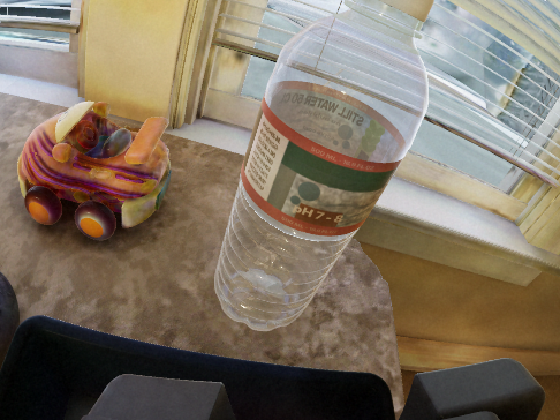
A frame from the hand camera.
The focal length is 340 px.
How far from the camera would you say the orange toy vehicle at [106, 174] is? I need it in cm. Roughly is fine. 19 cm
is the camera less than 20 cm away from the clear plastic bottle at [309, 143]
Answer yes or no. yes
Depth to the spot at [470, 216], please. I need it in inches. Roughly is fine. 19 in
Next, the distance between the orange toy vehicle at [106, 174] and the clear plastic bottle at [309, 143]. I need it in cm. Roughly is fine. 14 cm
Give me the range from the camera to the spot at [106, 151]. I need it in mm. 201 mm
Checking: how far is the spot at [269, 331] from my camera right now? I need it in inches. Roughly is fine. 8 in
